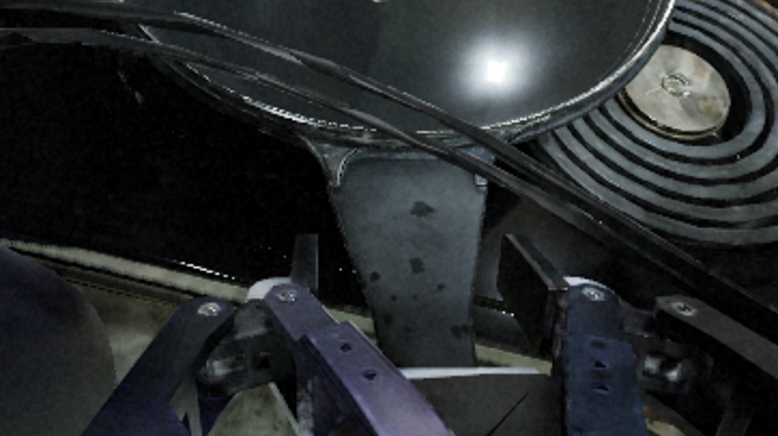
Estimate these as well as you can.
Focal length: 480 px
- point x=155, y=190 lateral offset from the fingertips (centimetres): 11.2 to the left
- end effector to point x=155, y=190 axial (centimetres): 7.1
